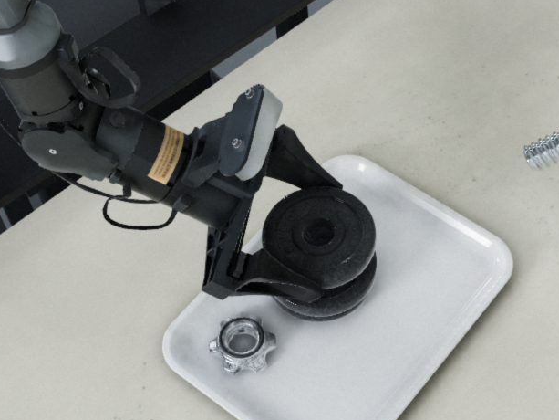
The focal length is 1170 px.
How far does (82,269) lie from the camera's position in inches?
40.37

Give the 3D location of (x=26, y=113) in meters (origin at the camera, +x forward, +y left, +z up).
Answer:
(0.830, 0.179, 0.068)

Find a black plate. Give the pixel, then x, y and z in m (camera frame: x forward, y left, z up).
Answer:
(307, 204), at (0.962, -0.023, 0.005)

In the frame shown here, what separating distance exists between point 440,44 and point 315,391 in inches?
15.30

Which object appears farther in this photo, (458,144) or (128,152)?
(458,144)

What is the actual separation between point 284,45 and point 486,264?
1.025 ft

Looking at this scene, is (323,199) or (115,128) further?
(323,199)

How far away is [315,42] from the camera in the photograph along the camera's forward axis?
45.48 inches

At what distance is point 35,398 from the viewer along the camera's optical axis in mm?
959

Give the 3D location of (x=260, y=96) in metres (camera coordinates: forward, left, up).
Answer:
(0.858, 0.014, 0.083)

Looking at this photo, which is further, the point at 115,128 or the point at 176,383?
the point at 176,383

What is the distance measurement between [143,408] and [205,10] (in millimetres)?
407

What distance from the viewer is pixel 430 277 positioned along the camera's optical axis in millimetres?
994

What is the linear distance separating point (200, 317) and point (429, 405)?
0.203m

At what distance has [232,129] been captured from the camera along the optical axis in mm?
858

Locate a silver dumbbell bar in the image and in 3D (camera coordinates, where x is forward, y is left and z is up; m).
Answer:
(537,160), at (0.932, -0.205, 0.039)

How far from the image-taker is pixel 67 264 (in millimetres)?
1030

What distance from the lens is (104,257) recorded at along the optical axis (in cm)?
103.1

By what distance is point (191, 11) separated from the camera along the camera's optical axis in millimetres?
1144

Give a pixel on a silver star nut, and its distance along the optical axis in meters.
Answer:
(241, 325), 0.963 meters
